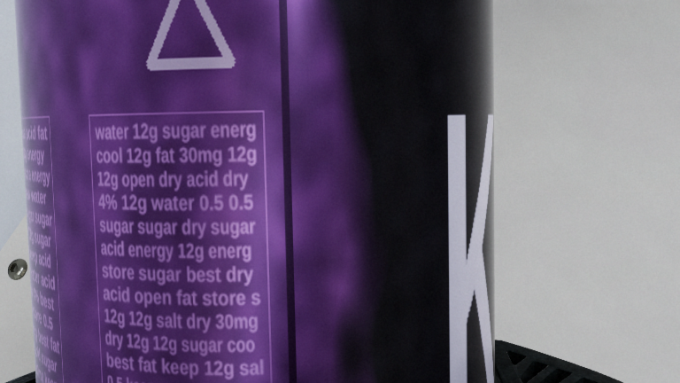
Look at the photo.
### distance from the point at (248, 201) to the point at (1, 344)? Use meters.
About 0.403 meters

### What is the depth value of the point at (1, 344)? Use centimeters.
About 42.4 centimeters

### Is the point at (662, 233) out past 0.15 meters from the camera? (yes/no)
Yes

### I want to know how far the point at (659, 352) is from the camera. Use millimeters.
About 314 millimeters

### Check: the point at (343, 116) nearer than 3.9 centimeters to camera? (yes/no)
No

